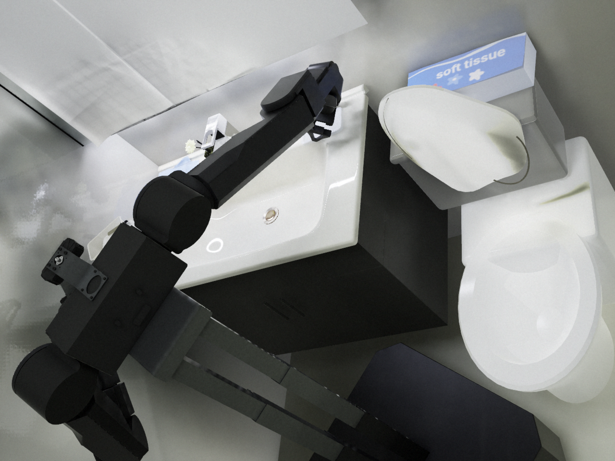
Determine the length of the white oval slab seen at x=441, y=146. 0.40 m
